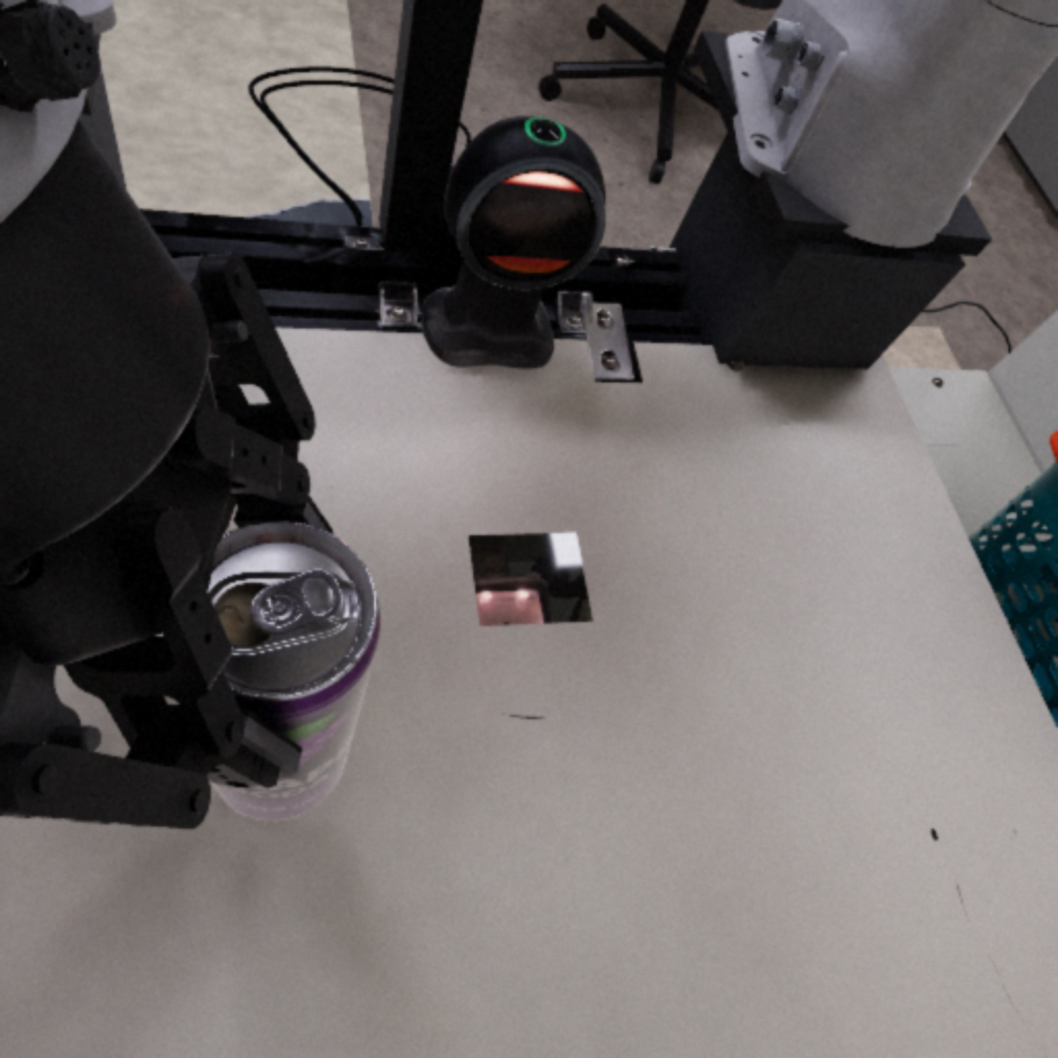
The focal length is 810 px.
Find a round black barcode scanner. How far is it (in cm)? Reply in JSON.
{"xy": [496, 193], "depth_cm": 46.8}
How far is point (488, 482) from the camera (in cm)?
52.5
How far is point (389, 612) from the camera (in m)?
0.465
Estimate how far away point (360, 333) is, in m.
0.558
